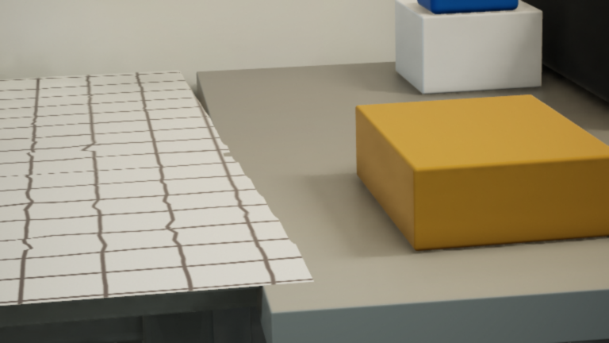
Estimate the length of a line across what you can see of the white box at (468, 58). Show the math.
Physical span ≈ 7.1 cm
Opposite edges: (468, 12), (468, 91)
Apparent span = 91 - 12 = 79 px
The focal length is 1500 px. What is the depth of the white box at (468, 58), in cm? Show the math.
Distance from the camera = focal length * physical span / apparent span = 1500 * 7.1 / 79 = 134.8 cm
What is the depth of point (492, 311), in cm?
82.8
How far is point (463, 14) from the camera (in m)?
1.317
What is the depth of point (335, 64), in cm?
147.7
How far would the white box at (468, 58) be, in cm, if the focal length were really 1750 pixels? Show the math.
Distance from the camera = focal length * physical span / apparent span = 1750 * 7.1 / 79 = 157.3 cm
